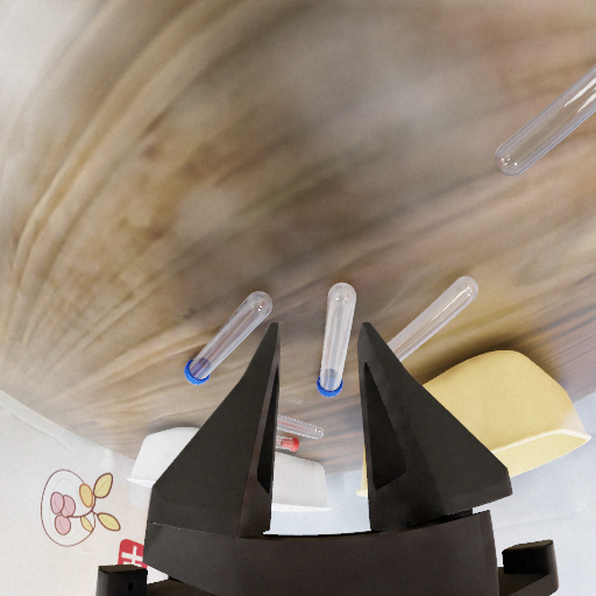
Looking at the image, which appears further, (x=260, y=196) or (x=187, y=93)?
(x=260, y=196)

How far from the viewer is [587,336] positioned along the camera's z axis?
15.1cm

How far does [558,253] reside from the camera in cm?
10.1

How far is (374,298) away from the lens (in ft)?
0.416

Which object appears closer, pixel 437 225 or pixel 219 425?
pixel 219 425

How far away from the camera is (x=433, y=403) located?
0.225ft

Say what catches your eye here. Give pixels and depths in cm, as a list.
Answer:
- blue capped test tube [334,360]: 14.1 cm

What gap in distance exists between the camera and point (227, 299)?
0.426 feet

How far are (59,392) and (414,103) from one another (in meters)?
0.392

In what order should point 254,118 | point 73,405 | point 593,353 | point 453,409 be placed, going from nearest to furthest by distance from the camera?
point 254,118 → point 453,409 → point 593,353 → point 73,405

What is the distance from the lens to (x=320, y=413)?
221mm

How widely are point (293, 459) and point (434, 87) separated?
1.161ft

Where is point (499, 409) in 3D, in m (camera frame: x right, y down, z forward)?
(0.105, 0.058, 0.122)

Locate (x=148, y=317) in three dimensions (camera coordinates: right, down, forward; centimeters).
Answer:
(-7.8, 1.0, 14.1)

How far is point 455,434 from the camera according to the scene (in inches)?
2.28

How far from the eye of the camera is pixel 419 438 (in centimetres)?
5.8

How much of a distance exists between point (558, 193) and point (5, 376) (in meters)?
0.555

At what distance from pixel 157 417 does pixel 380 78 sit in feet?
1.008
